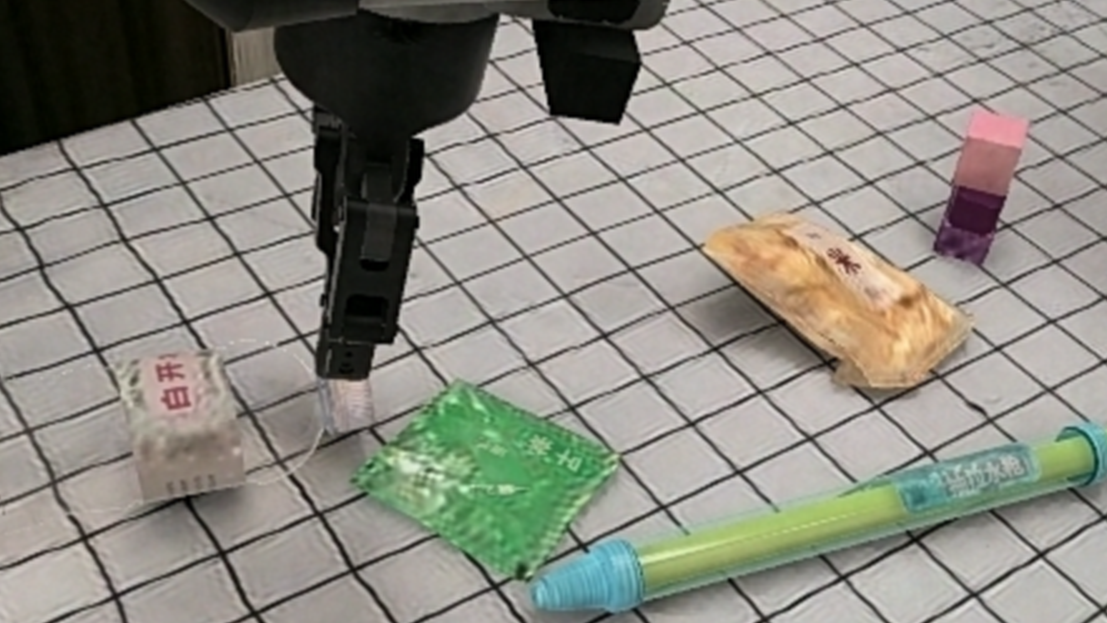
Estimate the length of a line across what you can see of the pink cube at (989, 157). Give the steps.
Physical size ≈ 4.5 cm
Edge pixels: (980, 190), (1001, 115)
Size in pixels = √((1001 − 980)² + (190 − 115)²) = 78 px
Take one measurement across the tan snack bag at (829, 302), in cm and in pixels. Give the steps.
Physical size ≈ 13.9 cm
Edge pixels: (713, 232), (933, 366)
Size in pixels = √((933 − 713)² + (366 − 232)²) = 258 px
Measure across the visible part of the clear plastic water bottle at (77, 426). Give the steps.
Physical size ≈ 6.2 cm
Edge pixels: (69, 369), (91, 512)
Size in pixels = √((91 − 69)² + (512 − 369)²) = 145 px
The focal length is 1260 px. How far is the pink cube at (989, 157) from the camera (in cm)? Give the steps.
Distance = focal length × physical size ÷ size in pixels = 1260 × 4.5 ÷ 78 = 72.7 cm
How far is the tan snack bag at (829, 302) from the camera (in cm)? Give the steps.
Distance = focal length × physical size ÷ size in pixels = 1260 × 13.9 ÷ 258 = 67.9 cm
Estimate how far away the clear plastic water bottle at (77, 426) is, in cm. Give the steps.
Distance = focal length × physical size ÷ size in pixels = 1260 × 6.2 ÷ 145 = 53.9 cm
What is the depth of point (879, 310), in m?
0.667
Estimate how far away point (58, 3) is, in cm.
93.4
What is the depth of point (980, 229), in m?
0.738
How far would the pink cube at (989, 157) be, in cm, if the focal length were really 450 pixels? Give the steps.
Distance = focal length × physical size ÷ size in pixels = 450 × 4.5 ÷ 78 = 26.0 cm
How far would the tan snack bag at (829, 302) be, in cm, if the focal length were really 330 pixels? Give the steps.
Distance = focal length × physical size ÷ size in pixels = 330 × 13.9 ÷ 258 = 17.8 cm
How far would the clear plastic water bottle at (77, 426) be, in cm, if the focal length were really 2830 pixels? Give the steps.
Distance = focal length × physical size ÷ size in pixels = 2830 × 6.2 ÷ 145 = 121.0 cm
